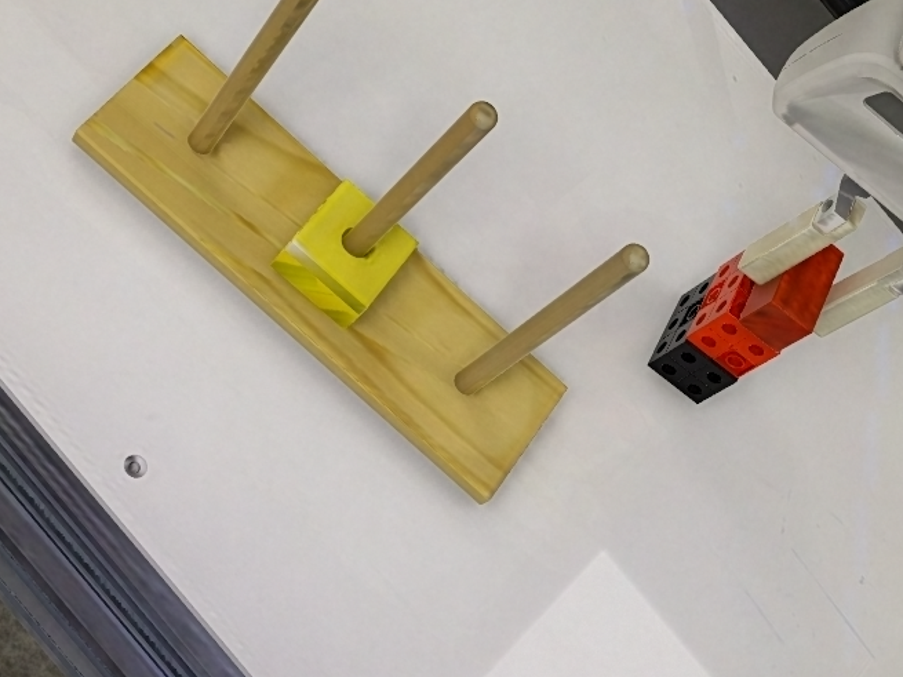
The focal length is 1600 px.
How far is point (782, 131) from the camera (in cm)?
103.7
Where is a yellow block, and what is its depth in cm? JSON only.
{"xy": [315, 244], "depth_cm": 78.8}
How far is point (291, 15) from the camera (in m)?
0.700
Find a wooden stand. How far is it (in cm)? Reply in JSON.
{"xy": [219, 204], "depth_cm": 80.7}
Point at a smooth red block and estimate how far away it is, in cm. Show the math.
Location: (796, 305)
Endpoints: (767, 281), (822, 306)
Span in pixels = √((822 - 767)² + (306 - 281)²) = 60 px
Real span ≈ 3.2 cm
Depth = focal length × real span / span in pixels = 1600 × 3.2 / 60 = 85.3 cm
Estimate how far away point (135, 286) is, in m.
0.792
